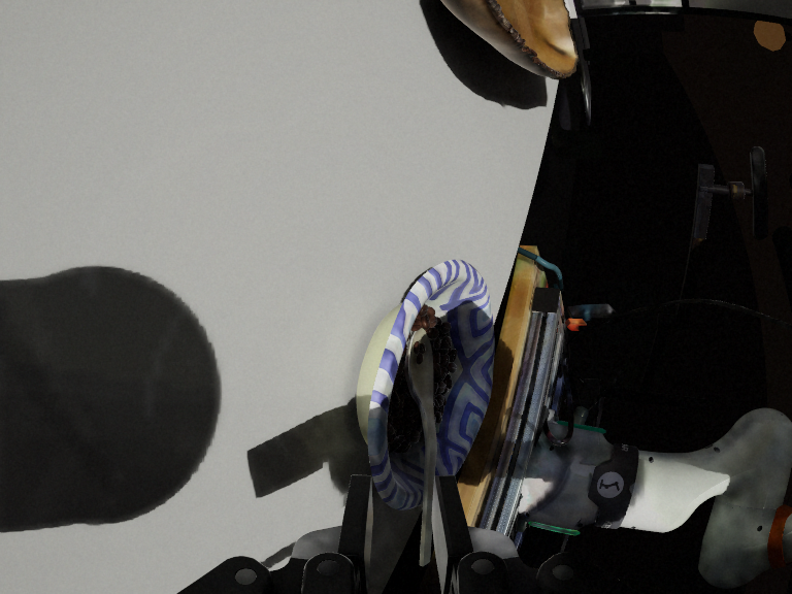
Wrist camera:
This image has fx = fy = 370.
Q1. Gripper aimed at the point at (265, 529), within 0.04 m?
Options: Yes | No
A1. No

Q2. What two moves in the plane at right angles to the fingers would put the TCP in line with the point at (322, 402)?
Options: 0.038 m left, 0.007 m up | 0.038 m right, 0.007 m up
A2. 0.038 m left, 0.007 m up

Q3. Along the gripper's pointing direction, how far is the fingertip plane from the spoon?
Options: 0.232 m | 0.066 m | 0.435 m | 0.123 m
A3. 0.123 m

Q4. How far forward, along the gripper's axis, is the point at (265, 529) from the tips of the jaws?
Options: 0.038 m | 0.023 m
A4. 0.023 m

Q5. What's the sideways correction so the jaws line up with the point at (627, 501)?
Options: 0.280 m left | 0.280 m right
A5. 0.280 m right

Q6. Should you shift left or right to be lined up with the spoon?
Options: left | right
A6. right

Q7. Along the approach vector, what's the offset from the TCP to the point at (322, 402)?
Options: 0.035 m | 0.061 m
A7. 0.061 m

